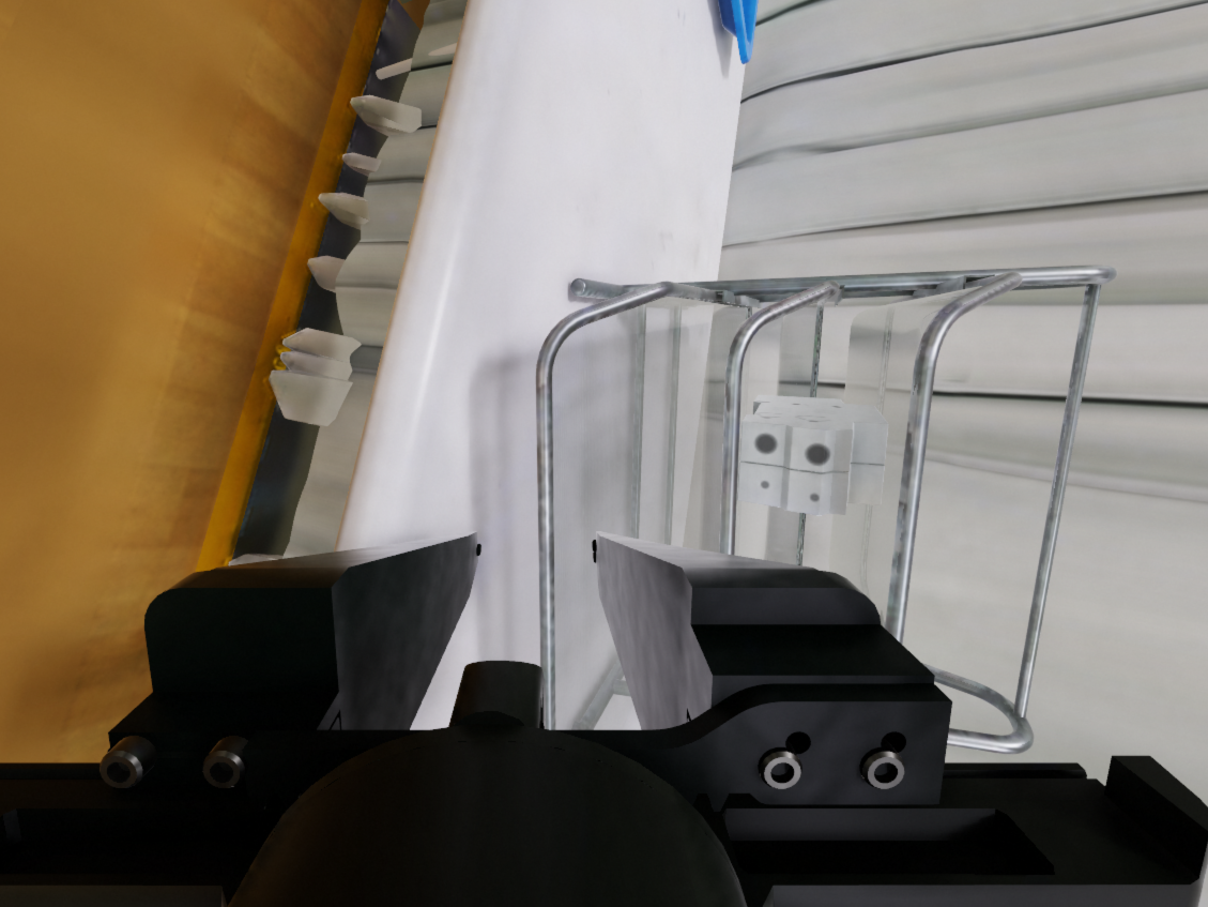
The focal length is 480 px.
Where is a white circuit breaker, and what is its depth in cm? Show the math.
Location: (828, 473)
Edge pixels: (740, 452), (884, 460)
Apparent span = √((884 - 740)² + (460 - 452)²) = 144 px
Actual span ≈ 5.4 cm
Distance from the camera = focal length × actual span / apparent span = 480 × 5.4 / 144 = 18.0 cm
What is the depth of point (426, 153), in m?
0.80
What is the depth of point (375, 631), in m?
0.09
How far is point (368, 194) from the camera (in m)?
0.82
